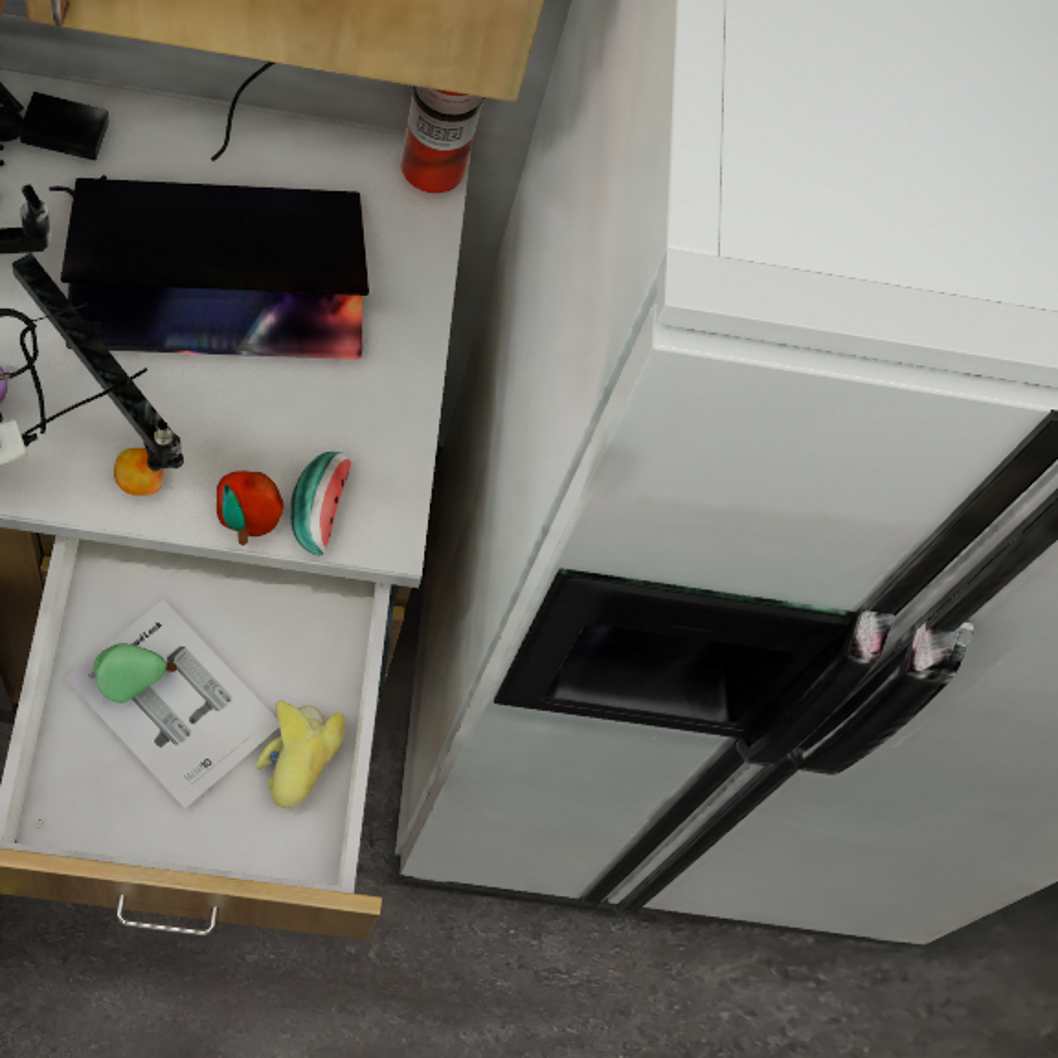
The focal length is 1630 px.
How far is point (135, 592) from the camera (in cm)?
197.5
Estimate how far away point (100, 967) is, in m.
2.483
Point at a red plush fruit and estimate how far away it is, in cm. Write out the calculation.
Pixel: (245, 500)
Opposite edges: (231, 472), (264, 534)
Size in the image = √((264 − 231)² + (534 − 472)²) = 70 px
Physical size ≈ 7.9 cm
Depth = focal length × physical size / size in the image = 1630 × 7.9 / 70 = 184.0 cm
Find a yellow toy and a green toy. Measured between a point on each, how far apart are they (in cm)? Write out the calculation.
Yellow toy: at (322, 742), depth ≈ 187.4 cm
Green toy: at (123, 667), depth ≈ 187.1 cm
Difference across the image ≈ 24.3 cm
Depth difference = 187.4 − 187.1 = 0.3 cm
Straight-line distance = √(difference across the image² + depth difference²) = √(24.3² + 0.3²) = 24.3 cm
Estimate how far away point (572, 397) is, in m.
1.409
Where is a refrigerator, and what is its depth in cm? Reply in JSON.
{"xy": [820, 531], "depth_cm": 130.3}
